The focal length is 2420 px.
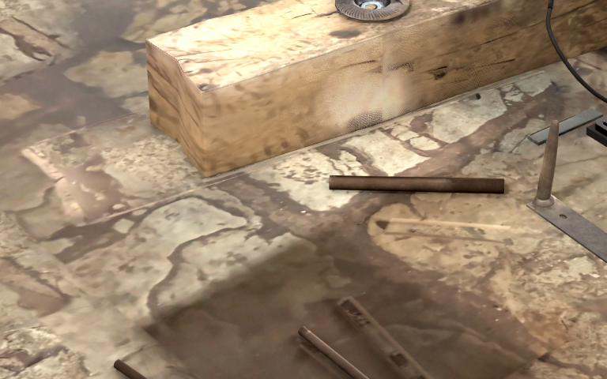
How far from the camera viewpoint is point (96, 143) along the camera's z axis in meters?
3.56

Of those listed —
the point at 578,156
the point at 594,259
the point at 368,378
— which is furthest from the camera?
the point at 578,156

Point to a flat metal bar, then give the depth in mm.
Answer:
(563,129), 3554 mm

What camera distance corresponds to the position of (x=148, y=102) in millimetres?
3650

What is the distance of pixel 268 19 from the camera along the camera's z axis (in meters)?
3.56

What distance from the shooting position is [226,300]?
10.584 ft

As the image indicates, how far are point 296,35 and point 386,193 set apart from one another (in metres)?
0.28

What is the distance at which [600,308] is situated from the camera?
10.489 feet

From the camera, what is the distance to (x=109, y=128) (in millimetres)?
3591

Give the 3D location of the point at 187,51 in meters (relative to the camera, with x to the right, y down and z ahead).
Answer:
(-0.167, -0.199, 3.485)

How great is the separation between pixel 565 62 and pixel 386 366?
63.6 centimetres

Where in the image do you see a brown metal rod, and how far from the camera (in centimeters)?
[344,182], 342.8 centimeters

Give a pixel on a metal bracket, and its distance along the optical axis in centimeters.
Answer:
[586, 235], 333.1 centimeters

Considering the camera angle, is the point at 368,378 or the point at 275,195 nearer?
the point at 368,378

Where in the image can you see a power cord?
[589,89]

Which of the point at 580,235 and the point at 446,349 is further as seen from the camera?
the point at 580,235

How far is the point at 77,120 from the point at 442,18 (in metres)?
0.57

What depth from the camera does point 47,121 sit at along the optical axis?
11.835ft

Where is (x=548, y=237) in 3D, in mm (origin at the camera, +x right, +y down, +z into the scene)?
(337, 66, 3334)

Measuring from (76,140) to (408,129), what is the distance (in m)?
0.49

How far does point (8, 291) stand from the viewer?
3.25 metres
